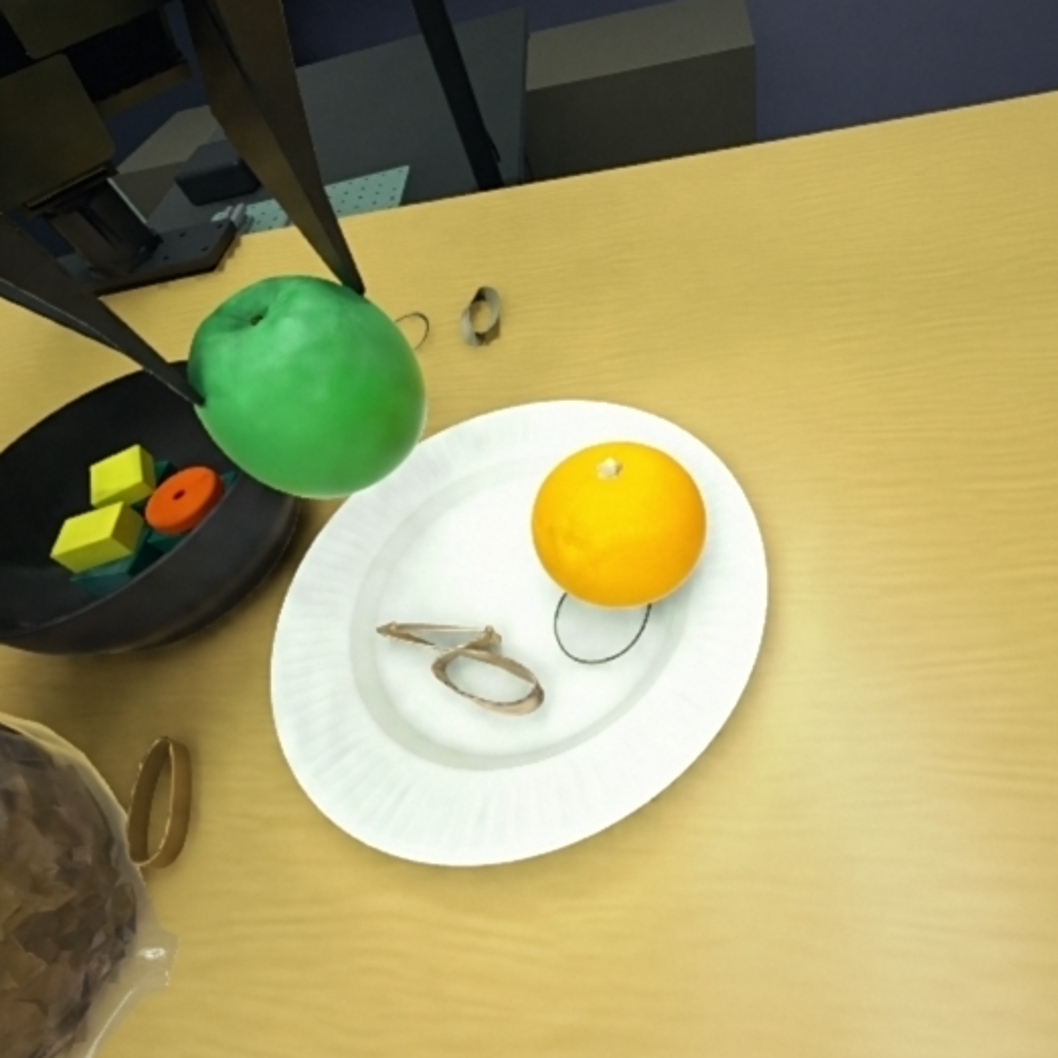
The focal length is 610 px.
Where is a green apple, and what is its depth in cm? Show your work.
Position in the image: (314, 431)
Edge pixels: (233, 461), (383, 311)
Span in pixels = √((383 - 233)² + (461 - 311)²) = 212 px
Physical span ≈ 7.5 cm
Depth = focal length × physical span / span in pixels = 610 × 7.5 / 212 = 21.6 cm
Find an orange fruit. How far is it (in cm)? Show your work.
Position in the image: (615, 510)
Edge pixels: (530, 524), (707, 524)
Span in pixels = 707 - 530 = 177 px
Physical span ≈ 7.3 cm
Depth = focal length × physical span / span in pixels = 610 × 7.3 / 177 = 25.2 cm
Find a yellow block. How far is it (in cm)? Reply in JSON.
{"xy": [100, 529], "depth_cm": 30.9}
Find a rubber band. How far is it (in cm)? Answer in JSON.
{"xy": [177, 812], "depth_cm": 25.6}
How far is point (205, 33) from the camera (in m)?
0.168
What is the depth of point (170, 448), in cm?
38.0
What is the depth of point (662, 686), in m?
0.242
